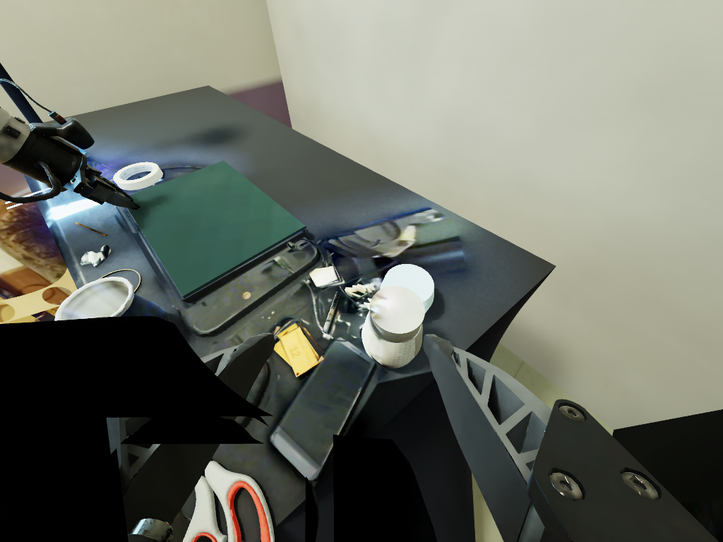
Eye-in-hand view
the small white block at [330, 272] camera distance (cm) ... 47
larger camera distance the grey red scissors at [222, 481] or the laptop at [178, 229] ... laptop
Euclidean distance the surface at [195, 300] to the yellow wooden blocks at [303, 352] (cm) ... 21
